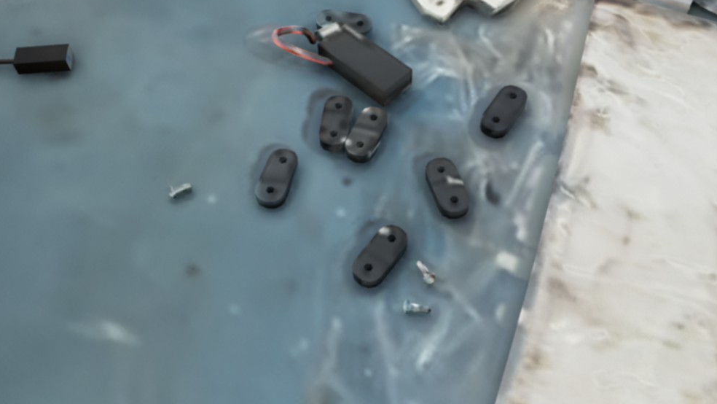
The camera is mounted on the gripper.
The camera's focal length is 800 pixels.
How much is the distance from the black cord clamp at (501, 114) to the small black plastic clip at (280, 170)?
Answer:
75 mm or so.
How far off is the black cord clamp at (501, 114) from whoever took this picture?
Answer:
I'd estimate 265 mm.
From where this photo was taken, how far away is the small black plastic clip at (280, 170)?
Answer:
Approximately 256 mm.
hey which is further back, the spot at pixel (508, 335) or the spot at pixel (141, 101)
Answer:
The spot at pixel (141, 101) sits farther back.
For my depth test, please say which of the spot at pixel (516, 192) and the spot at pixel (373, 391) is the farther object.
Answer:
The spot at pixel (516, 192) is farther.
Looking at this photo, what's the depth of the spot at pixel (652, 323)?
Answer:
It's about 224 mm away.
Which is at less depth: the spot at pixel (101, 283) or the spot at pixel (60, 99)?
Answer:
The spot at pixel (101, 283) is in front.
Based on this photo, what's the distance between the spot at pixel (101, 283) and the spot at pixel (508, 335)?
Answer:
They're about 122 mm apart.
